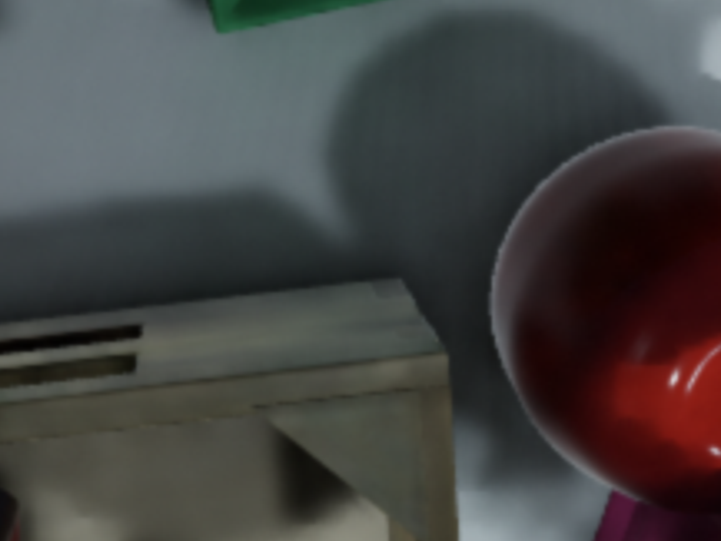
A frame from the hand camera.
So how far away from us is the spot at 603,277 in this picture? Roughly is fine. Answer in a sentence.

The depth of the spot at 603,277 is 0.20 m.

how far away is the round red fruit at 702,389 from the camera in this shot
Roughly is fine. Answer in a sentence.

The depth of the round red fruit at 702,389 is 0.20 m.

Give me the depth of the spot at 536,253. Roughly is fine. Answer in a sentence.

From where the picture was taken, the spot at 536,253 is about 0.21 m away.

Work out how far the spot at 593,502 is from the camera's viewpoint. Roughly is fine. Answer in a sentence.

The spot at 593,502 lies at roughly 0.29 m from the camera.

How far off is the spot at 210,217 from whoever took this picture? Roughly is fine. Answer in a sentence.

Looking through the camera, the spot at 210,217 is about 0.25 m away.

